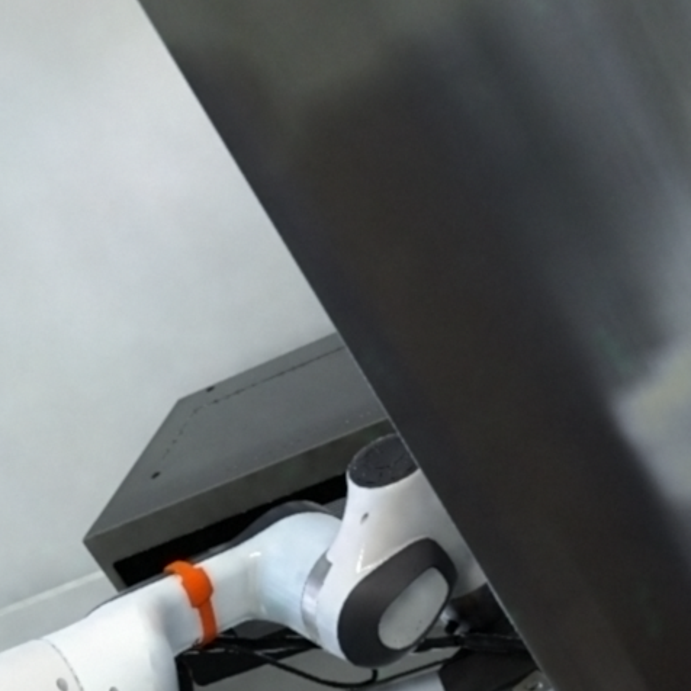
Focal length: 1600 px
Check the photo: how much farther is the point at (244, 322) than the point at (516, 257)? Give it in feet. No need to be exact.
about 4 ft
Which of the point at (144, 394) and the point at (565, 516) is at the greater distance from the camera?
the point at (144, 394)
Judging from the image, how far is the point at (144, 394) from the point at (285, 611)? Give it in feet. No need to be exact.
about 3 ft
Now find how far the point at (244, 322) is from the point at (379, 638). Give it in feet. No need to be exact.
about 3 ft
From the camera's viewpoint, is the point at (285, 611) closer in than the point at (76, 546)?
yes
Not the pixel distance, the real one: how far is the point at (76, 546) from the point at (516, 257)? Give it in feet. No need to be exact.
about 5 ft
